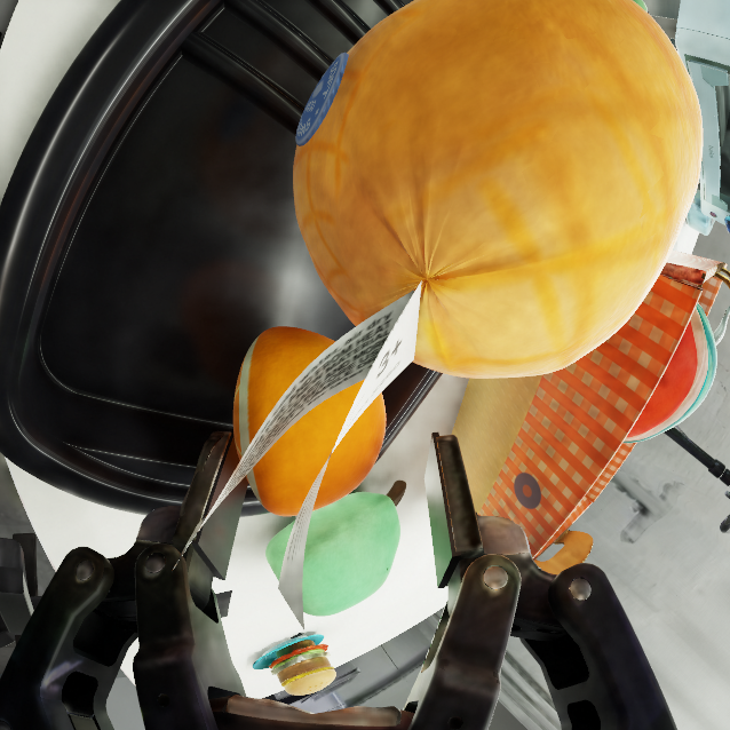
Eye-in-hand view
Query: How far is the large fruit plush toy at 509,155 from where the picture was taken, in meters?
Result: 0.034 meters
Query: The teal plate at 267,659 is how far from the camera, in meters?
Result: 0.348 meters
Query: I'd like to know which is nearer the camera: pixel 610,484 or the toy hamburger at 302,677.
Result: the toy hamburger at 302,677
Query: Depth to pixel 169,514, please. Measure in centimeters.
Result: 7.8 centimeters
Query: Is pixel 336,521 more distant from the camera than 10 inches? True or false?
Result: false
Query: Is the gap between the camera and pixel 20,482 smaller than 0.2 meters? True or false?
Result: true
